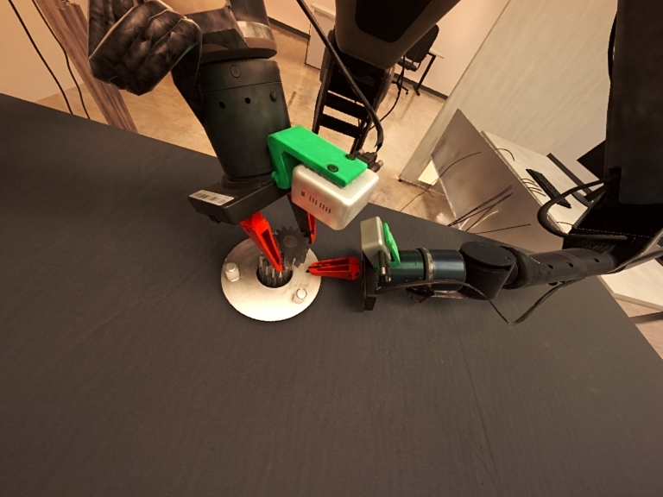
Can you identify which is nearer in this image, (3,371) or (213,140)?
(213,140)

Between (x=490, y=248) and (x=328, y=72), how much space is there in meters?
0.550

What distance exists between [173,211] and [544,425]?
0.626m

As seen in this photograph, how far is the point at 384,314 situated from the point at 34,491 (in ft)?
1.142

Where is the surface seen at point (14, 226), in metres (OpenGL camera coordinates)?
(-0.371, 0.026, -0.227)

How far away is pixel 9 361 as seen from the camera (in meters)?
0.172

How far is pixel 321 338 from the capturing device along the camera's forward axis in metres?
0.256

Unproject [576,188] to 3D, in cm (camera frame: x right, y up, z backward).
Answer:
(39.7, 9.7, -31.5)

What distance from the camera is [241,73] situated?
100mm

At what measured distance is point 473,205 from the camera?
1.320 m

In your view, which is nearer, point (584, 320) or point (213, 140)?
point (213, 140)

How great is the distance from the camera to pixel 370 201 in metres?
1.933

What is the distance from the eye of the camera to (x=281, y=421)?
0.201 meters

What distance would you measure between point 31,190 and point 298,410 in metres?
0.438

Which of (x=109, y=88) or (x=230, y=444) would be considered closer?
(x=230, y=444)

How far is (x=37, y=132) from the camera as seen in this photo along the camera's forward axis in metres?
0.302

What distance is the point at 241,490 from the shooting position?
17.0 cm
